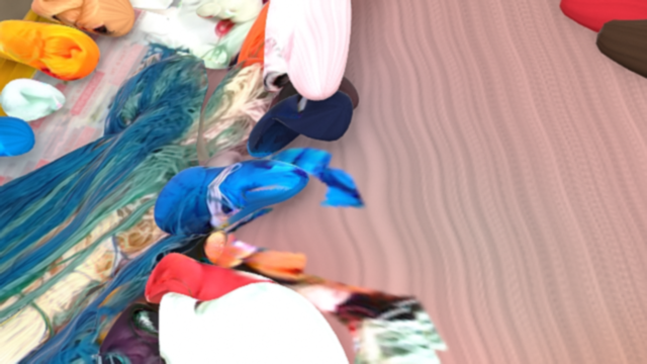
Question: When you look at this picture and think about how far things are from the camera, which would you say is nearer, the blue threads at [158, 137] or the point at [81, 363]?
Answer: The point at [81, 363] is in front.

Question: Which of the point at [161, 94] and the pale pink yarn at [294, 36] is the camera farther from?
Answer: The point at [161, 94] is the more distant one.

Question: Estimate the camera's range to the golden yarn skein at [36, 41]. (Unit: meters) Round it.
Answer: Roughly 0.90 m.

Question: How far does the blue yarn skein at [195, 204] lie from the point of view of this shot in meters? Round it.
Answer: Depth: 0.62 m.

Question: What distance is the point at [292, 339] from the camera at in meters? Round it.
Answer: The camera is 0.47 m from the point at [292, 339].

